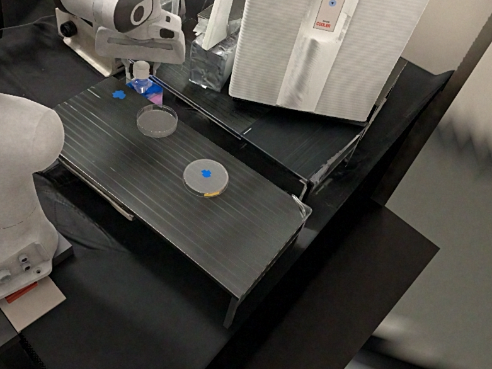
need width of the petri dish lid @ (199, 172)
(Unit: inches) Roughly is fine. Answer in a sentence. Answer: The petri dish lid @ (199, 172) has a width of 4 inches.
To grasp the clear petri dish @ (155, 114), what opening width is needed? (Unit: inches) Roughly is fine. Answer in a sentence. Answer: From the image, the width of the clear petri dish @ (155, 114) is estimated at 4 inches.
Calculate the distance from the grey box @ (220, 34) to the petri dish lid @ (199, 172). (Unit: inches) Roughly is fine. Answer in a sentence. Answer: The actual distance between the grey box @ (220, 34) and the petri dish lid @ (199, 172) is close to 14 inches.
